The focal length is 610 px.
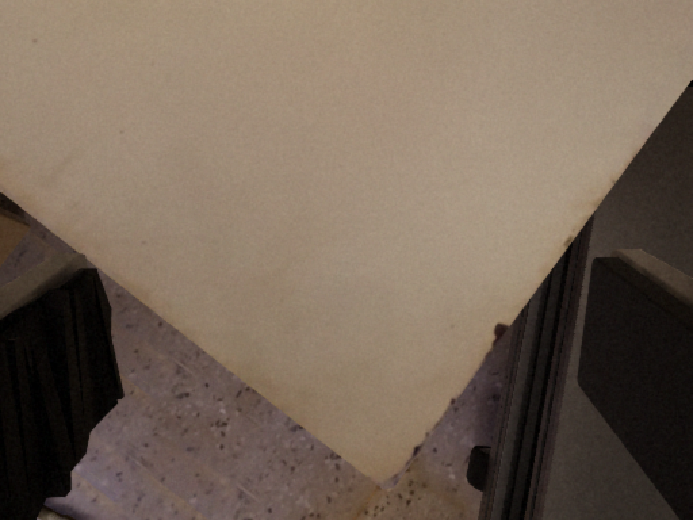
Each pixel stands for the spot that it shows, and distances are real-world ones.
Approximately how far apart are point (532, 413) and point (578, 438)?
0.134 metres

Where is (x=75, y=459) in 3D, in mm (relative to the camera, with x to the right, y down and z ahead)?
(-31, 23, 69)

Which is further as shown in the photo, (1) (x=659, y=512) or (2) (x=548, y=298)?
(2) (x=548, y=298)

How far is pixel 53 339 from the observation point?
6.6cm

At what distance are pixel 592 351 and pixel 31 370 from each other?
0.067m

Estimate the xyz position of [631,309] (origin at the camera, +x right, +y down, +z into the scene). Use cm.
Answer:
(3.3, 0.6, 7.0)

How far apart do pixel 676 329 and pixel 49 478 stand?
0.217ft

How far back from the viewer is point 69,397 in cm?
6.7

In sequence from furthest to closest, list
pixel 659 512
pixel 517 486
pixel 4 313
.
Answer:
pixel 517 486 > pixel 659 512 > pixel 4 313

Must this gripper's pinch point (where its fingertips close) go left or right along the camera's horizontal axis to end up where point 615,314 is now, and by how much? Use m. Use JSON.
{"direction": "right", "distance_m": 0.032}

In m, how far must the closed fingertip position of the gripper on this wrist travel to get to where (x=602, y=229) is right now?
0.473

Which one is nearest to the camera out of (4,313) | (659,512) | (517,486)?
(4,313)

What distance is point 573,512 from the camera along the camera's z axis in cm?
47.8

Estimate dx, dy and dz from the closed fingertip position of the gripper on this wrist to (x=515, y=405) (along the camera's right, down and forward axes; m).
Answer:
(0.170, 0.139, 0.536)

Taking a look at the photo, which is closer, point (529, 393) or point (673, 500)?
point (673, 500)

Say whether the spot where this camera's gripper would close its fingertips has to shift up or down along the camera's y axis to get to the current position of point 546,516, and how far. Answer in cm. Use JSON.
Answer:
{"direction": "down", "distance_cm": 19.1}

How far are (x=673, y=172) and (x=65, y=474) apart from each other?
1.798 ft

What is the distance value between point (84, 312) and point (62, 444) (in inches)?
0.62

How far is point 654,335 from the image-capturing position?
6.5 cm

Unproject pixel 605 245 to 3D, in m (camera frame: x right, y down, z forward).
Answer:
(0.213, -0.012, 0.504)

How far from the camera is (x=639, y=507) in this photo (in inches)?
18.89

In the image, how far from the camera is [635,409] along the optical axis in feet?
0.228

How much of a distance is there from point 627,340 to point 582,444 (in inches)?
18.18

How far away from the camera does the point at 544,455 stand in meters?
0.500

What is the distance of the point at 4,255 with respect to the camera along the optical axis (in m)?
0.487

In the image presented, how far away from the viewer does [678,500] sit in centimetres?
6.1

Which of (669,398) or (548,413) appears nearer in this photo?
(669,398)
